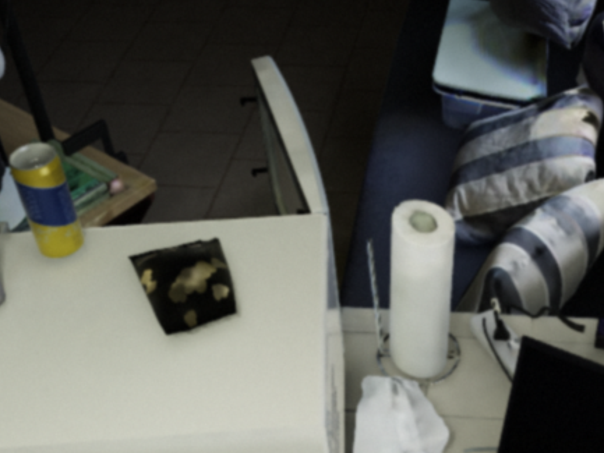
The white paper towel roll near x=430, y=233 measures 0.3 ft across.
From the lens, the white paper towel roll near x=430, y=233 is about 4.4 ft away.
